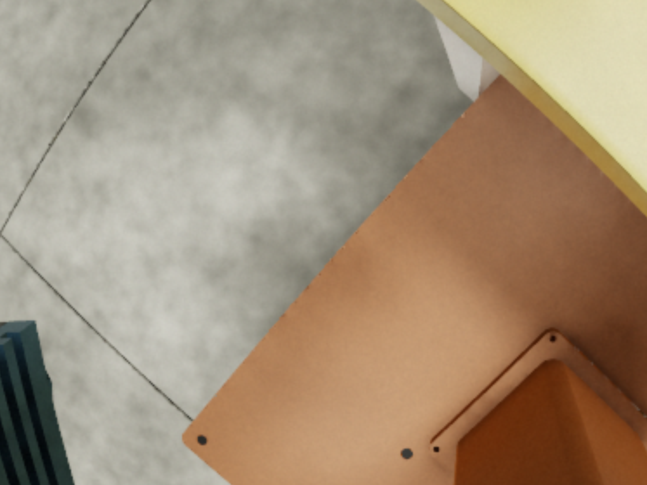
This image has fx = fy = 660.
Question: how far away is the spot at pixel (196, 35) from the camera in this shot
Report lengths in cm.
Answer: 88.0cm.

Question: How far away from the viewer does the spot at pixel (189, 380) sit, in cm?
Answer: 96.8cm.

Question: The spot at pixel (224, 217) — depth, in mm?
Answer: 913mm.

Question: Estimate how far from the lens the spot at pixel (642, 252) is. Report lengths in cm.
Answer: 55.7cm.

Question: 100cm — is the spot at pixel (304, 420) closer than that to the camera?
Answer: Yes.

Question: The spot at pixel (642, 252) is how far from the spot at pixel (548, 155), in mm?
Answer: 125mm.

